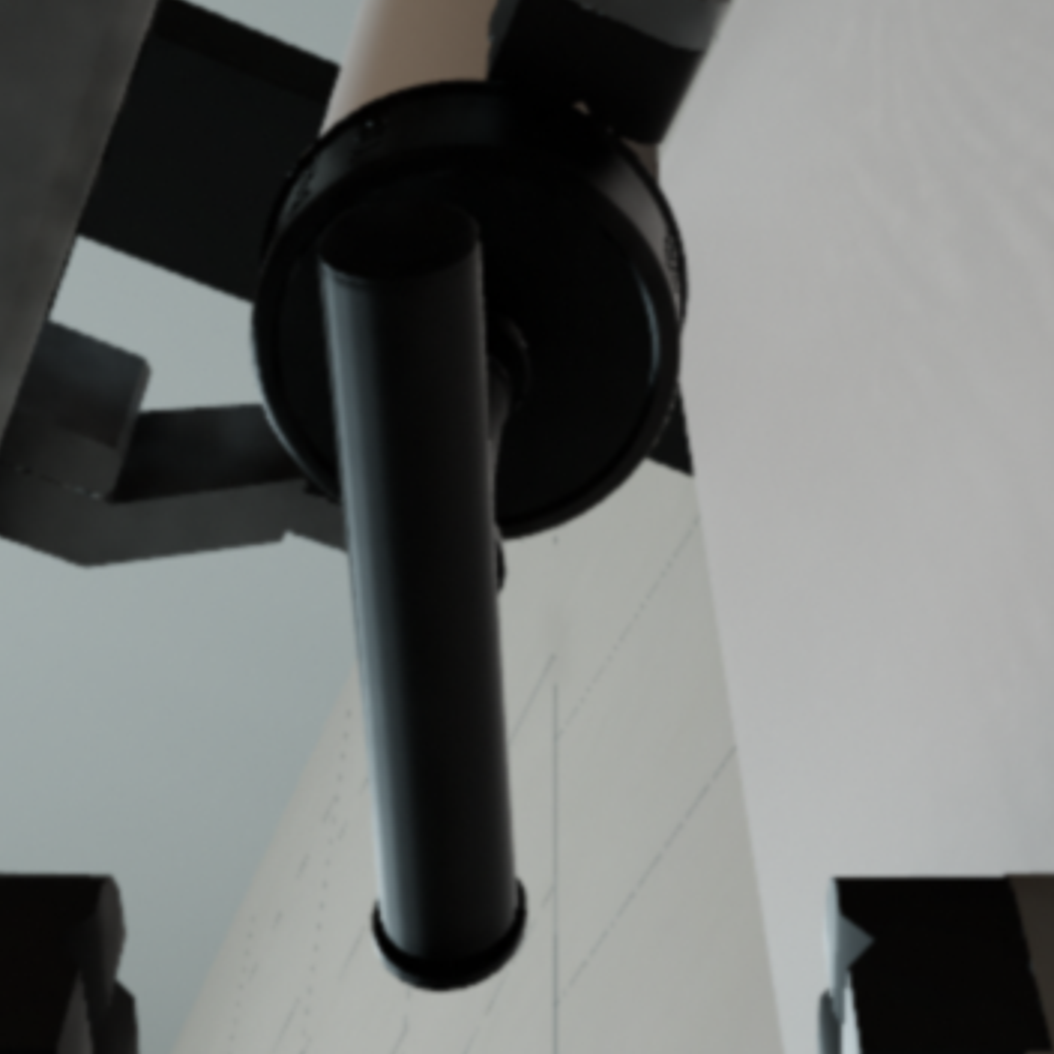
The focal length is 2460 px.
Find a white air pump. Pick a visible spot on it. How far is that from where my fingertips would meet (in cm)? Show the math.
Where the fingertips would meet: pixel (476, 952), depth ≈ 14.2 cm
White air pump: pixel (549, 372), depth ≈ 21.4 cm
Forward = object depth - fingertip depth = 21.4 - 14.2 = 7.2 cm
Right of the fingertips ≈ 0.3 cm
Down from the fingertips ≈ -4.3 cm
Straight-line distance = √(forward² + right² + down²) = √(7.2² + 0.3² + (-4.3)²) = 8.4 cm
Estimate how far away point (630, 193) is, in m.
0.21
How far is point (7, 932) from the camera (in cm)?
12.9
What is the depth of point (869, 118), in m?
0.76
